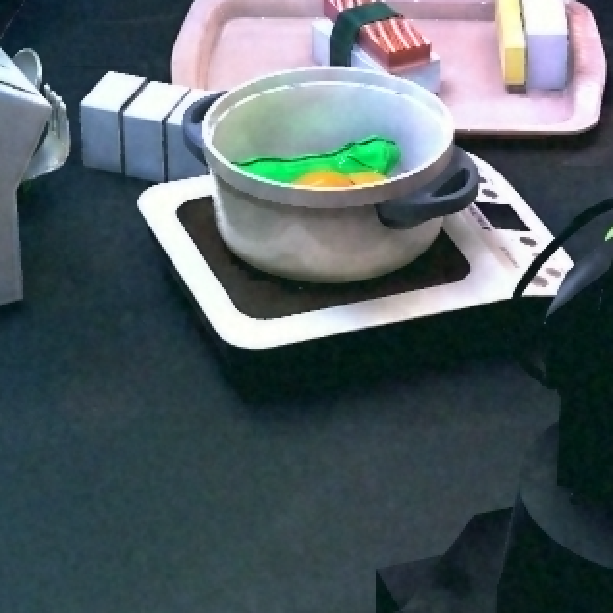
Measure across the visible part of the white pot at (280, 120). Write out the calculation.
Real size ≈ 11.8 cm
Opposite edges: (214, 214), (454, 127)
Size in the image = sqrt((454 - 214)^2 + (214 - 127)^2) = 255 px
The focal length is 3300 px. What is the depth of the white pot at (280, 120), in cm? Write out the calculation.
Depth = focal length * real size / size in the image = 3300 * 11.8 / 255 = 152.7 cm
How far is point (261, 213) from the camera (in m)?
1.493
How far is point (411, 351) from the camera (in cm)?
151.5
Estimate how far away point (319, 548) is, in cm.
140.1
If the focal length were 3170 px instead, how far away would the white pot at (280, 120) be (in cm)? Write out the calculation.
Depth = focal length * real size / size in the image = 3170 * 11.8 / 255 = 146.7 cm
